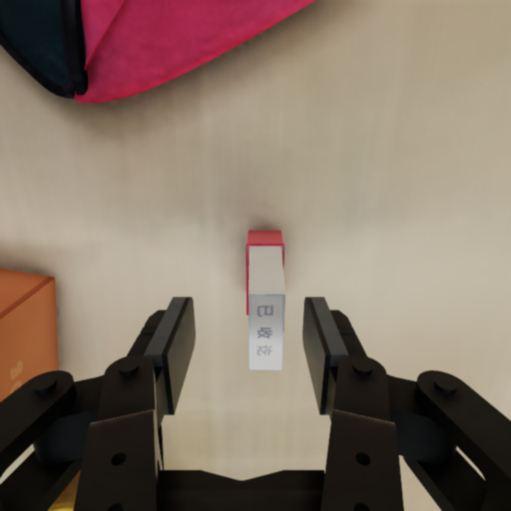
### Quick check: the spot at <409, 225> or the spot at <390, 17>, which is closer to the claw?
The spot at <409, 225>.

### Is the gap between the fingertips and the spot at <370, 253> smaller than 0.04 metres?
No.

